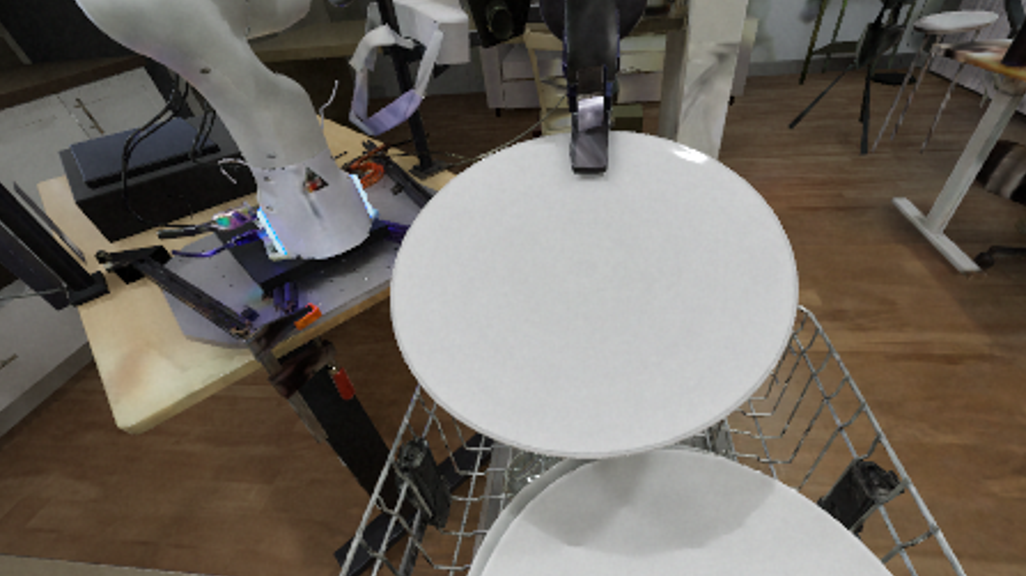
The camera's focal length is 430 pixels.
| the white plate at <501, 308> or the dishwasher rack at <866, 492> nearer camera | the white plate |
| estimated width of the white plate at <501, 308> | 20 cm |
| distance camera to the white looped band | 83 cm |
